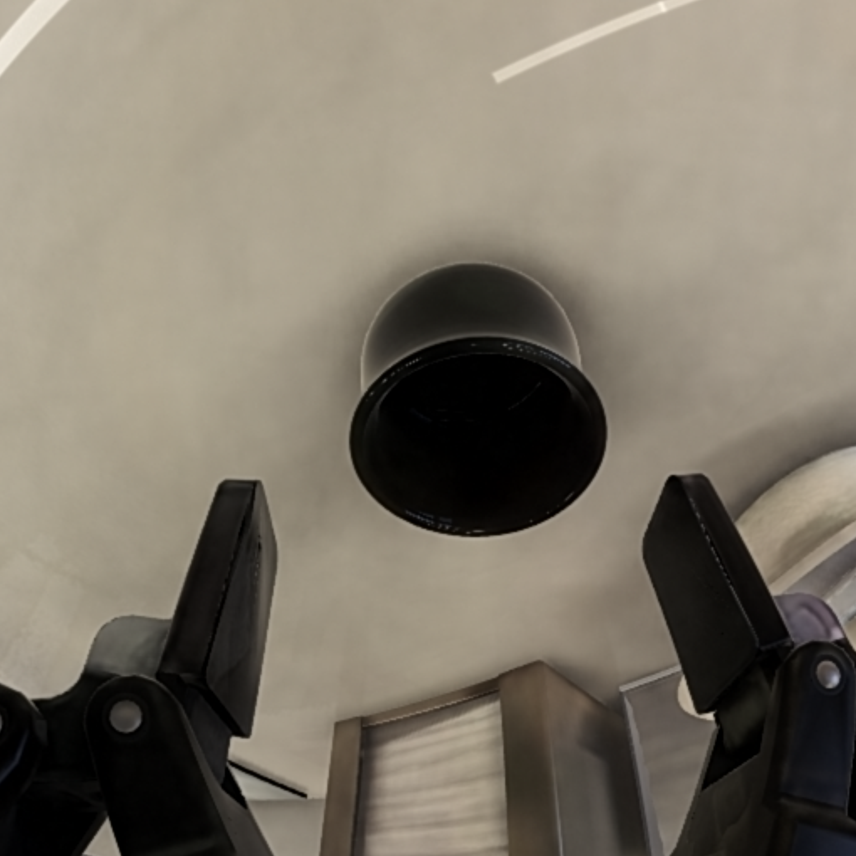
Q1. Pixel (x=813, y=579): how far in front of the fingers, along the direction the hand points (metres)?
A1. About 0.012 m.

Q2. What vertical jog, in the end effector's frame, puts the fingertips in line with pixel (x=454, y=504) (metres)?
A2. Down: 0.022 m.

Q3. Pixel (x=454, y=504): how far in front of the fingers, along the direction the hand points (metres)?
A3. About 0.018 m.

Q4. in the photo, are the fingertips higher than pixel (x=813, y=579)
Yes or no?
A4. Yes.

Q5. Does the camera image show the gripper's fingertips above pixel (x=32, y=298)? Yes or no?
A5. No.

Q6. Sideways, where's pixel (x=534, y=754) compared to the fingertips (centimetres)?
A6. Right: 4.6 cm.

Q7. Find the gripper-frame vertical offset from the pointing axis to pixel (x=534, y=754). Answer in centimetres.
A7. Down: 17.7 cm.

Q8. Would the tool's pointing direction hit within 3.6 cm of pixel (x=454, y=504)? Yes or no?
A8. Yes.

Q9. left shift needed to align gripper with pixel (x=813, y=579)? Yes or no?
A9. No.

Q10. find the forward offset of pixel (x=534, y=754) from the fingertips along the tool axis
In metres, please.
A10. About 0.006 m.

